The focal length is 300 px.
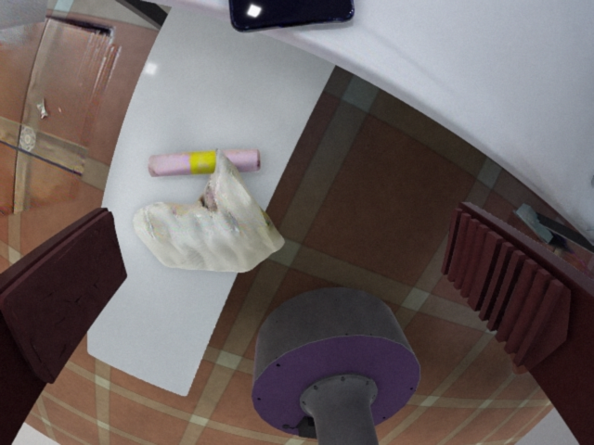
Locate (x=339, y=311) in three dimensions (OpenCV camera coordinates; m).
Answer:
(0.126, 0.267, 0.855)

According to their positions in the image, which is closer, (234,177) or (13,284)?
(13,284)

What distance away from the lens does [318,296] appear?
947 millimetres

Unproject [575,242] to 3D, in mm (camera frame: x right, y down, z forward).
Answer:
(1042, 75, 768)

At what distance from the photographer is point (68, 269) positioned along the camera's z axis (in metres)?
0.050

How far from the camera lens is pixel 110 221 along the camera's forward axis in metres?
0.069

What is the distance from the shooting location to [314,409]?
0.775m

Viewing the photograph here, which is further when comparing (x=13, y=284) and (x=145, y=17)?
(x=145, y=17)

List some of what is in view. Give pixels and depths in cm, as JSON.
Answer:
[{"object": "pink roll", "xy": [168, 161], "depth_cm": 36.2}]

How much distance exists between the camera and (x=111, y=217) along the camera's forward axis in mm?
70

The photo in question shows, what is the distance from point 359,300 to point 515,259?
92.6 cm

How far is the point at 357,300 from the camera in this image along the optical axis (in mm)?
924

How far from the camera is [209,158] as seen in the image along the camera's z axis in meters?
0.365

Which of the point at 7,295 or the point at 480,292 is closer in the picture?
the point at 7,295

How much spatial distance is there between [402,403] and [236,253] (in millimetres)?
903

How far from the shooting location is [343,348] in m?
0.767

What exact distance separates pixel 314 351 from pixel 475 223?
0.786m

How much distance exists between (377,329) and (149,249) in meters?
0.644
